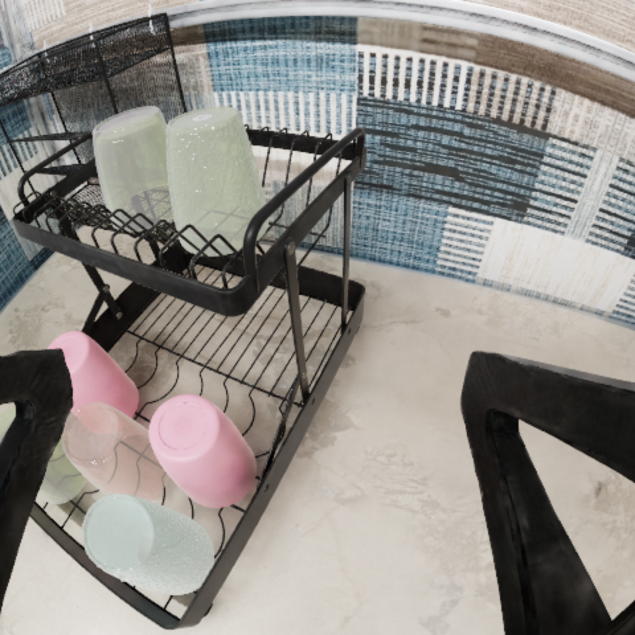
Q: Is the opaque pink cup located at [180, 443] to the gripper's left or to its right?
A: left
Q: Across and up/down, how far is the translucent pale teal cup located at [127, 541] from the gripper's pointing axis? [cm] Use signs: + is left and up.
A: [11.2, -16.6]
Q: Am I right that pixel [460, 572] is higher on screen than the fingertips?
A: no
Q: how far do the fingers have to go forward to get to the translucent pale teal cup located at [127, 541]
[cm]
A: 5.9
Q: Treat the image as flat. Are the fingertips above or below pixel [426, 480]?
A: above
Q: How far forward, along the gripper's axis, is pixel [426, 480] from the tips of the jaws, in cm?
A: 20.0
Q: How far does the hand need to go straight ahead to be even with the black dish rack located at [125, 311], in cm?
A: 35.3
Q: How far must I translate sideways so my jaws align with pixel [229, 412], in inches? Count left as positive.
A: 3.6
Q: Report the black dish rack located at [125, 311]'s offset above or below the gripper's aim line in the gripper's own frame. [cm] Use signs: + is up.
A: -12.1
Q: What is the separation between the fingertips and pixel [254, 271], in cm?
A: 12.3
